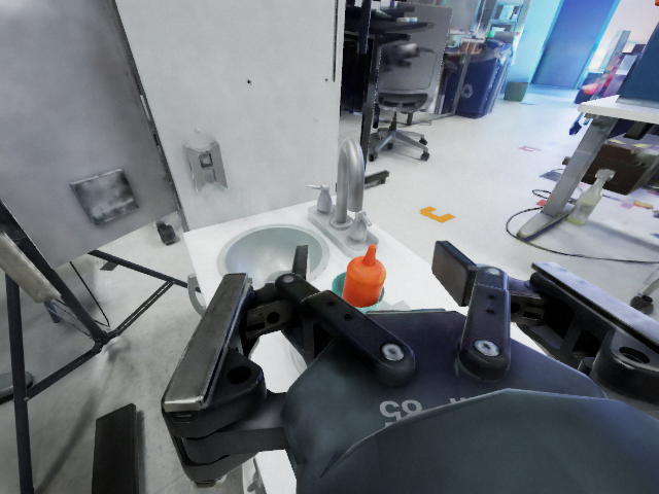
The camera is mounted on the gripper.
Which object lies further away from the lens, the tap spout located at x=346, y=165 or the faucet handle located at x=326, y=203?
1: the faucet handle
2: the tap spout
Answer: 1
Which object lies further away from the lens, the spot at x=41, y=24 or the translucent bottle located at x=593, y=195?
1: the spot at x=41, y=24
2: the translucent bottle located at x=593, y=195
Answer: 2
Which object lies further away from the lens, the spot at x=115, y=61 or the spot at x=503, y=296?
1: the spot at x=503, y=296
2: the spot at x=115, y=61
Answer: 2
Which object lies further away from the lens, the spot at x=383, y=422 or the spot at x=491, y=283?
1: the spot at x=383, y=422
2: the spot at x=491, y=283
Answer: 2
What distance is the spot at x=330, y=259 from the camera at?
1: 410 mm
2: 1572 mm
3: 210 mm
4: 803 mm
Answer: 1
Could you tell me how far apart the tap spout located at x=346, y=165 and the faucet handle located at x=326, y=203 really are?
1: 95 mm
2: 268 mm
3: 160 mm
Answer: 1
